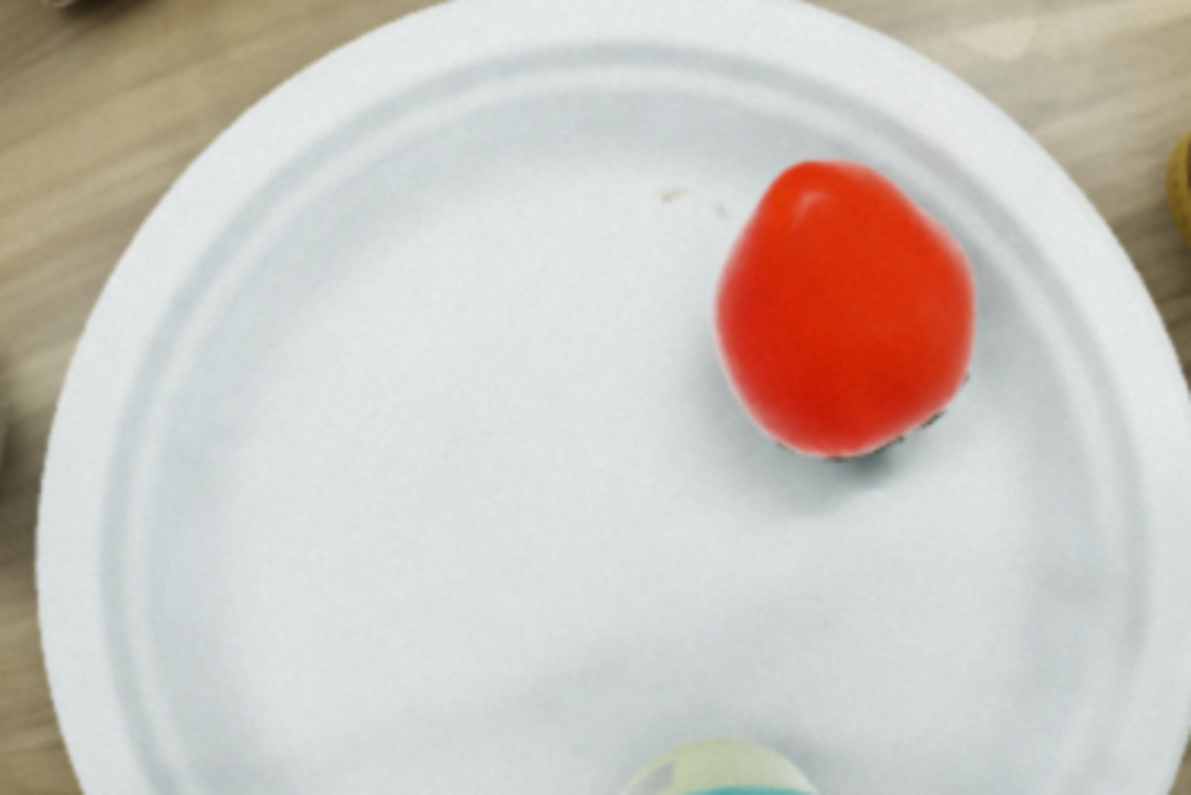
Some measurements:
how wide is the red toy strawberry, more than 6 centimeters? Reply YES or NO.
NO
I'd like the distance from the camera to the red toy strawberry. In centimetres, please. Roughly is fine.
13 centimeters
